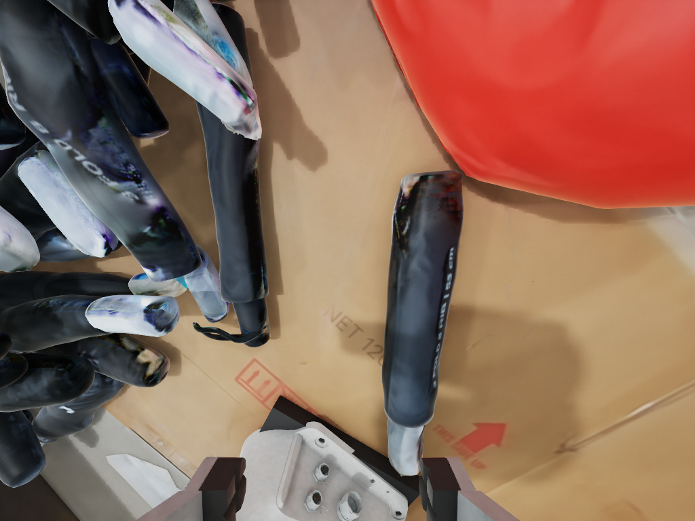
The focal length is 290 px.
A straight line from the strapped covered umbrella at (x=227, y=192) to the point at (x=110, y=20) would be 12.4 cm long.
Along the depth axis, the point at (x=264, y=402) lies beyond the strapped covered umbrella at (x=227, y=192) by 12.4 cm.
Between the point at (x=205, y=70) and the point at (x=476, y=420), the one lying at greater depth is the point at (x=476, y=420).
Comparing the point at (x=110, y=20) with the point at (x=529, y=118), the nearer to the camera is the point at (x=529, y=118).
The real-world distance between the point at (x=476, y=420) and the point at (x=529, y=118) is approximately 32.0 cm.
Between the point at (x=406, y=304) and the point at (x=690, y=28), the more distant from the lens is the point at (x=406, y=304).
